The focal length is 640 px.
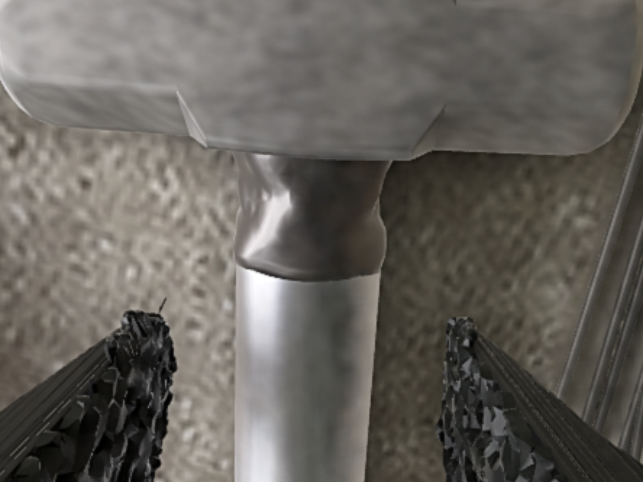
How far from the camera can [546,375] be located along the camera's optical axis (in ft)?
0.416

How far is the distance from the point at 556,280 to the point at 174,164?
74 mm

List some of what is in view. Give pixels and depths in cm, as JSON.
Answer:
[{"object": "sledgehammer", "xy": [228, 45], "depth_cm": 8.0}]

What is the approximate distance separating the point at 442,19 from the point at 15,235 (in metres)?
0.089

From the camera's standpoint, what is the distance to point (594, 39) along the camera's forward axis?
78 mm

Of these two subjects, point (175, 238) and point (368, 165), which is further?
point (175, 238)

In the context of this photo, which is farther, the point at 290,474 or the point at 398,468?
the point at 398,468

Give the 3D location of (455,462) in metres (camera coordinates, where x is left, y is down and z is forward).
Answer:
(-0.019, 0.031, 0.092)

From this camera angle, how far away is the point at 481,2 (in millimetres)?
78

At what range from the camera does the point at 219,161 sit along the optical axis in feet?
0.379

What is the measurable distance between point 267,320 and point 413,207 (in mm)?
37

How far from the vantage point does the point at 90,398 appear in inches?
2.73

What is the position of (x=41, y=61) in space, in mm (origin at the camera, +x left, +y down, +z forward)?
(36, -23, 82)

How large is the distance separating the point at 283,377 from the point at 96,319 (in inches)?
1.87

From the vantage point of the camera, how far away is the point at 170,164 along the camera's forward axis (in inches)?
4.57

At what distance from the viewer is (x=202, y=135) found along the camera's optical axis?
85mm

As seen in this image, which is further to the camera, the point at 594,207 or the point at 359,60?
the point at 594,207

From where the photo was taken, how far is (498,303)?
122 millimetres
